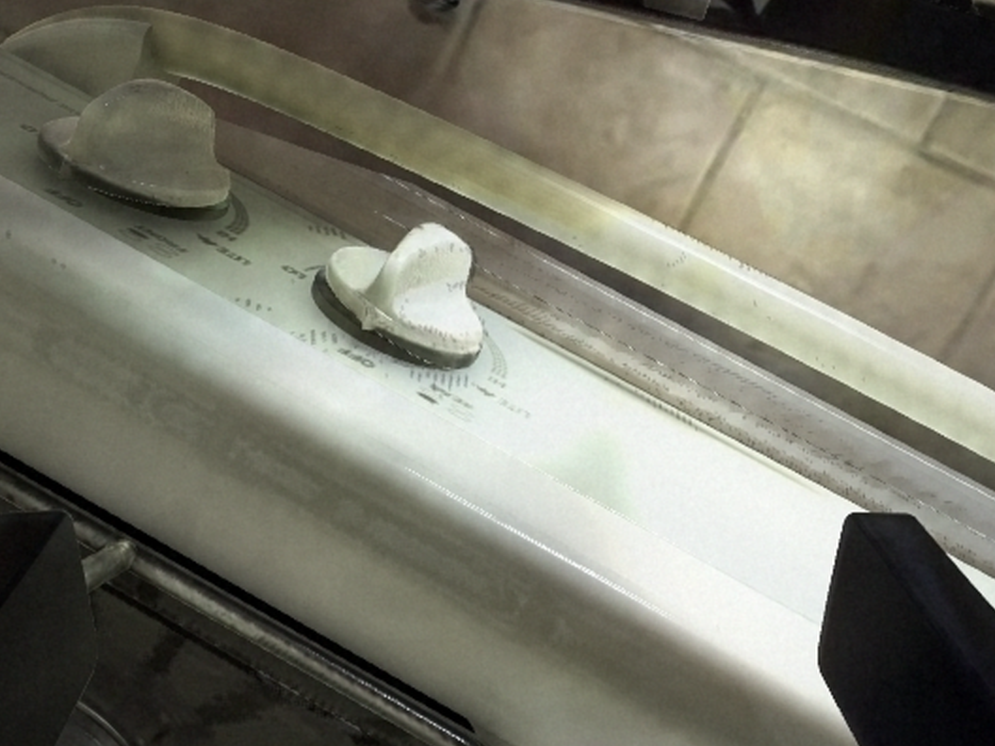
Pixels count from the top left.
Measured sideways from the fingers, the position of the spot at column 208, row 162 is 72mm left.
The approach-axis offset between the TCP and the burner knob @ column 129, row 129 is 171mm.
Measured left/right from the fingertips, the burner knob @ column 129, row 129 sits 86mm left.
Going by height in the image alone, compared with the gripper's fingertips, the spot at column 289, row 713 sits lower.
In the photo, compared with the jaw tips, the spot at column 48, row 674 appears lower.
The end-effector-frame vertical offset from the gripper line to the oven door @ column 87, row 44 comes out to 41mm up.
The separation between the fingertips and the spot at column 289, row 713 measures 158mm.
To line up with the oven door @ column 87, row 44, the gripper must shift left.
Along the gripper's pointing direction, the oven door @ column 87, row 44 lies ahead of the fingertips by 259mm.
